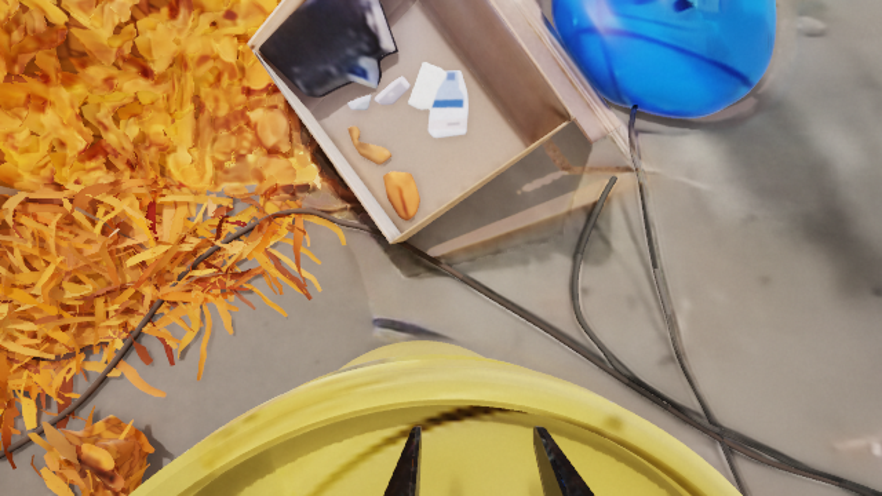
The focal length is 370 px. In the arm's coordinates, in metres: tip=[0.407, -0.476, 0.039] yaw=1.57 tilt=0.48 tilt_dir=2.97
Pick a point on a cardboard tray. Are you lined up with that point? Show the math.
Cardboard tray: pixel (536, 80)
Spot straight below the gripper: (458, 392)
Gap right in the picture ≈ 0.095 m
Gap up in the picture ≈ 0.229 m
Picture right, in the arm's axes = (cos(yaw), sin(yaw)) = (cos(1.57), sin(1.57)) = (0.001, 1.000)
Picture up, in the arm's axes = (-sin(yaw), cos(yaw)) = (-1.000, 0.001)
Move = gap right × picture right + gap up × picture up = 0.095 × (0.001, 1.000) + 0.229 × (-1.000, 0.001) = (-0.229, 0.095) m
Goal = tip + move = (0.407, -0.476) + (-0.229, 0.095) = (0.178, -0.381) m
Length of the move = √((-0.229)² + 0.095²) = 0.248 m
Lined up (within 0.02 m)? 0.248 ≥ 0.02, so no
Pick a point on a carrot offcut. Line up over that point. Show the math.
Carrot offcut: pixel (370, 152)
Spot straight below the gripper: (458, 392)
Gap right in the picture ≈ -0.066 m
Gap up in the picture ≈ 0.204 m
Picture right, in the arm's axes = (cos(yaw), sin(yaw)) = (cos(1.57), sin(1.57)) = (0.001, 1.000)
Picture up, in the arm's axes = (-sin(yaw), cos(yaw)) = (-1.000, 0.001)
Move = gap right × picture right + gap up × picture up = -0.066 × (0.001, 1.000) + 0.204 × (-1.000, 0.001) = (-0.204, -0.066) m
Goal = tip + move = (0.407, -0.476) + (-0.204, -0.066) = (0.203, -0.542) m
Length of the move = √((-0.204)² + (-0.066)²) = 0.214 m
Lined up already (within 0.02 m)? 0.214 ≥ 0.02, so no
